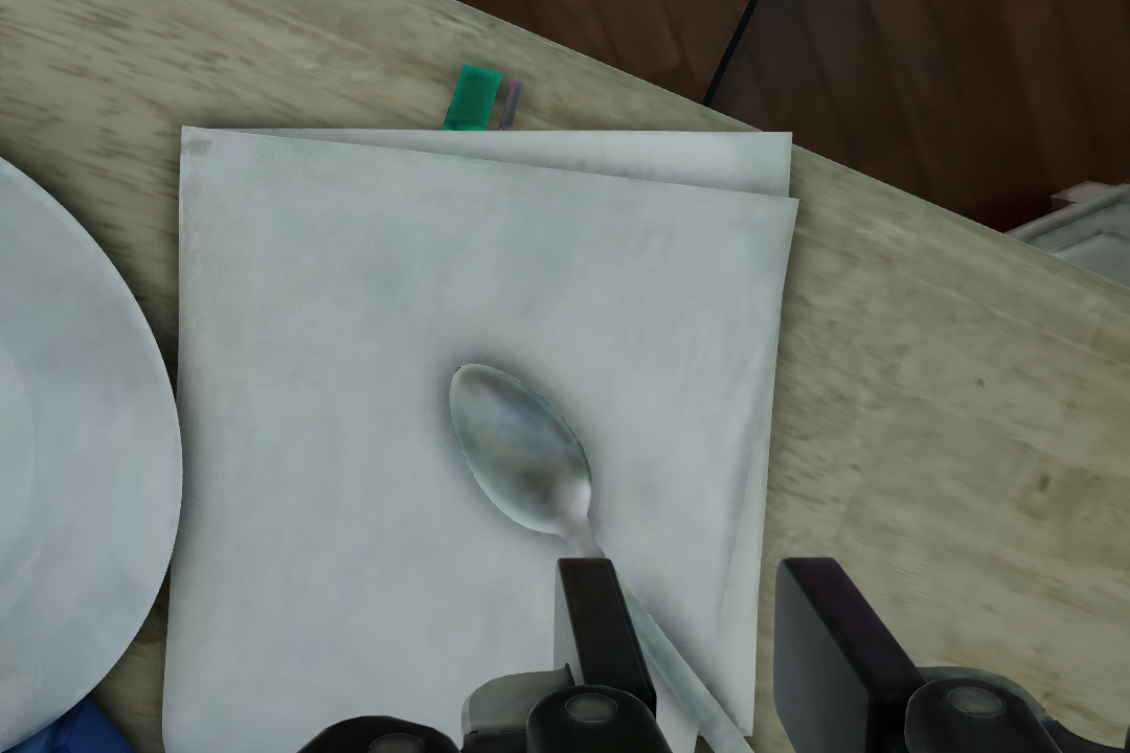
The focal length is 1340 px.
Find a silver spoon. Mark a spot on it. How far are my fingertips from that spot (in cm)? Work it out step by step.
Where the fingertips would meet: pixel (689, 625), depth ≈ 17.1 cm
Silver spoon: pixel (513, 439), depth ≈ 34.1 cm
Ahead = object depth - fingertip depth = 34.1 - 17.1 = 17.0 cm
Right of the fingertips ≈ -2.0 cm
Down from the fingertips ≈ -1.6 cm
Distance = √(ahead² + right² + down²) = √(17.0² + (-2.0)² + (-1.6)²) = 17.2 cm
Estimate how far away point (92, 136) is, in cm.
31.8
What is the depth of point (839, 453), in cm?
35.4
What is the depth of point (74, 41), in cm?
31.2
